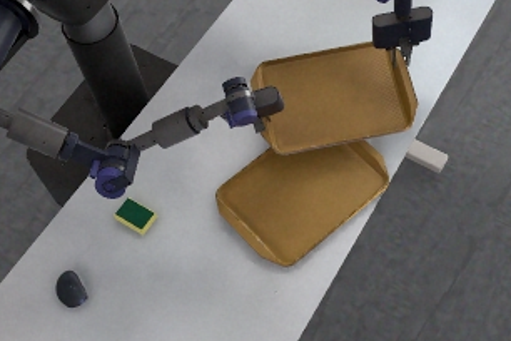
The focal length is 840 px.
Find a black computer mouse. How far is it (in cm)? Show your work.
Location: (69, 291)
Edges: (60, 274), (78, 305)
Size in the image = sqrt((78 - 60)^2 + (305 - 274)^2) = 36 px
Actual size: about 9.7 cm
Depth = focal length * actual size / size in the image = 840 * 9.7 / 36 = 226.3 cm
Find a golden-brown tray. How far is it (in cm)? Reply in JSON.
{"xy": [323, 181], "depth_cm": 228.6}
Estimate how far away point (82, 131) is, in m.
2.829
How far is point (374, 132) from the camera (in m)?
2.276
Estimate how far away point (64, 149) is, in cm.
196.5
